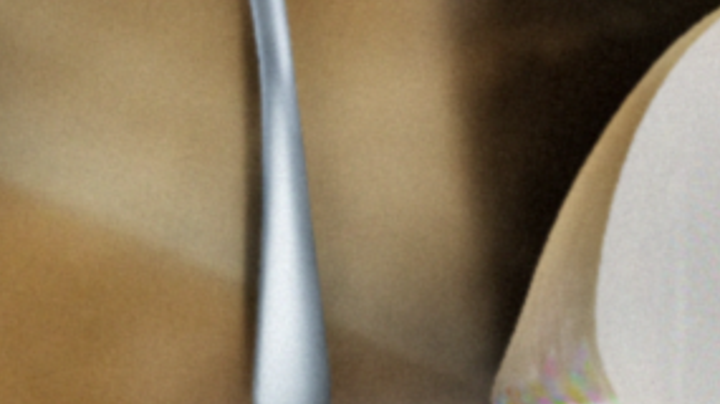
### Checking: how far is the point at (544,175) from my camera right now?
Close to 251 mm.

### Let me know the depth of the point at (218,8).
It's roughly 240 mm from the lens.

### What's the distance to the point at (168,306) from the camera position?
About 250 mm.

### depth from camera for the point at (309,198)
The camera is 238 mm from the point at (309,198).

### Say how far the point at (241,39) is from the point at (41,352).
That's roughly 61 mm.

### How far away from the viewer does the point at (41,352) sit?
Estimated at 249 mm.

